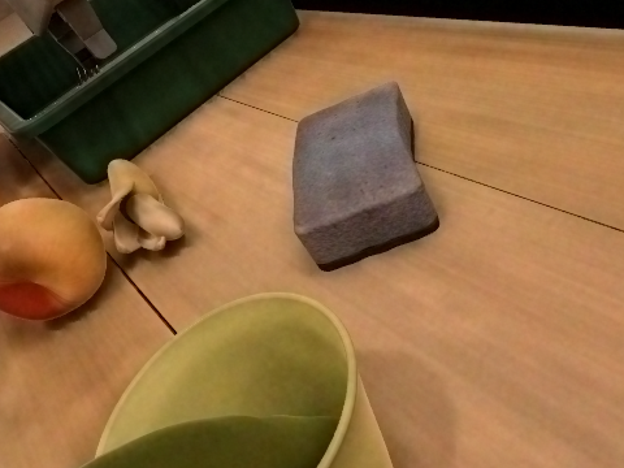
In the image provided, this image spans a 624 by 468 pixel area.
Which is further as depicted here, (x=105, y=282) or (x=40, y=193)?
(x=40, y=193)

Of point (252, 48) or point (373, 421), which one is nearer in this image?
point (373, 421)

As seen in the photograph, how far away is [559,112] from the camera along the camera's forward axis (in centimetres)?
29.4

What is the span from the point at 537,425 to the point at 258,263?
0.178 metres

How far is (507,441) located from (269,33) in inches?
17.27

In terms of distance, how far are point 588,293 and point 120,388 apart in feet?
0.742

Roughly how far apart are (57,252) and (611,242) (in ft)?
0.932

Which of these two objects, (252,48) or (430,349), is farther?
(252,48)

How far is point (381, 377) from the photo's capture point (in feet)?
0.757

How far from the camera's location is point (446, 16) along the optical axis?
2.387ft

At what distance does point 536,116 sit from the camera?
0.300 metres

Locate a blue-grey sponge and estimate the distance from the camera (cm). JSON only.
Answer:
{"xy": [334, 220], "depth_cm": 26.9}

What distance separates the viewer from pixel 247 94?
0.499 meters

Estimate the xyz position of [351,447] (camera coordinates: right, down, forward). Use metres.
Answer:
(0.010, 0.054, 0.146)

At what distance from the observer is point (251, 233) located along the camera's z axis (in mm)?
347

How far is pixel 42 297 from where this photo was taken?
35.3cm

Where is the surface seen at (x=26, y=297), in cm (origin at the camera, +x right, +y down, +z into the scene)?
(-16.0, 3.6, 35.0)

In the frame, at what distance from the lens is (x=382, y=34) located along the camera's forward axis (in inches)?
18.23
